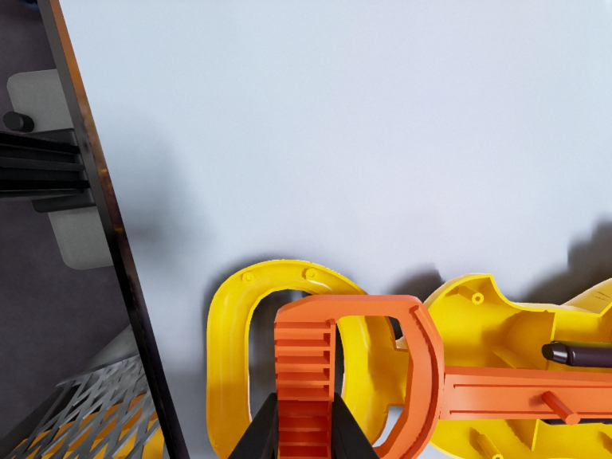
The real-world distance between the brown pin at x=571, y=351 and the grey plastic crate at x=128, y=374 is approximately 62 cm.
The z-distance from the camera to the brown pin at x=571, y=351 is 9 cm.
The straight-line distance between the surface at x=205, y=137 and the surface at x=135, y=393 is 49 cm.
The z-distance from the camera to the grey plastic crate at x=128, y=374 is 47 cm.
The surface at x=212, y=391 and the surface at x=131, y=374 sit about 52 cm from each other.
The depth at the surface at x=212, y=391 is 9 cm.
The depth at the surface at x=205, y=137 is 10 cm.
From the lens, the surface at x=250, y=131 is about 10 cm away.
